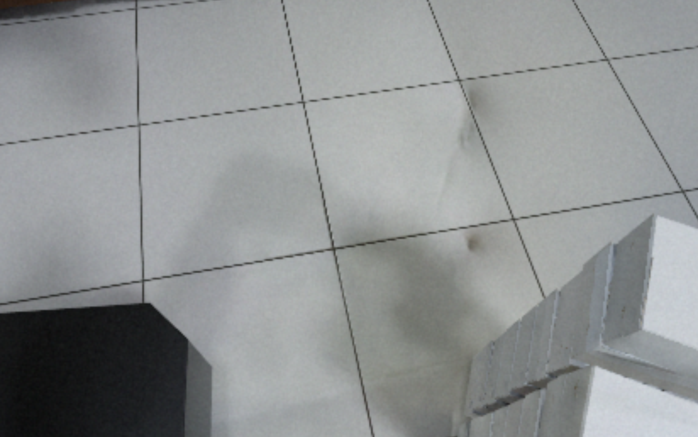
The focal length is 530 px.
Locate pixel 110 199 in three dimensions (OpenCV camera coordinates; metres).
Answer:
(-0.533, -0.043, 1.158)

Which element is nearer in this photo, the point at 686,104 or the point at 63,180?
the point at 63,180

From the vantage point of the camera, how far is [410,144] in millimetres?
1264

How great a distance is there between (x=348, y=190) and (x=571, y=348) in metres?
0.70

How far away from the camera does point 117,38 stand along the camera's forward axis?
1373 mm

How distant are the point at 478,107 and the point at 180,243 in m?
0.78

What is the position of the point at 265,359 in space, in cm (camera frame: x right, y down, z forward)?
(-16.3, 27.2, 102.2)

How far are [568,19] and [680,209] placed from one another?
0.60 metres

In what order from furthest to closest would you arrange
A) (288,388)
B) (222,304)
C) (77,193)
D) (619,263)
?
(77,193) → (222,304) → (288,388) → (619,263)

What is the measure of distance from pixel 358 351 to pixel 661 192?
0.78 m

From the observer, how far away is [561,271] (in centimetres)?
113.8

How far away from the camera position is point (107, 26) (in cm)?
139.0

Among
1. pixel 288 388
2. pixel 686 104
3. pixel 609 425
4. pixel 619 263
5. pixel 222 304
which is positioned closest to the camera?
pixel 609 425

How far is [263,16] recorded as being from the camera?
1433 millimetres

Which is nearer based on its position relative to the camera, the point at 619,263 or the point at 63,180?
the point at 619,263

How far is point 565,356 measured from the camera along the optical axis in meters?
0.58

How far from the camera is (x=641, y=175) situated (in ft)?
4.12

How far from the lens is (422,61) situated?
138.4cm

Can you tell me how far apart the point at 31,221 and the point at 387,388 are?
834 millimetres

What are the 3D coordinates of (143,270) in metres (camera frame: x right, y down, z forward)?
(-0.431, 0.108, 1.088)

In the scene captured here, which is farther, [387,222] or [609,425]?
[387,222]

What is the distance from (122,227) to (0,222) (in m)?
0.27

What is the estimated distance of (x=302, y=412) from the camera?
98.3 cm
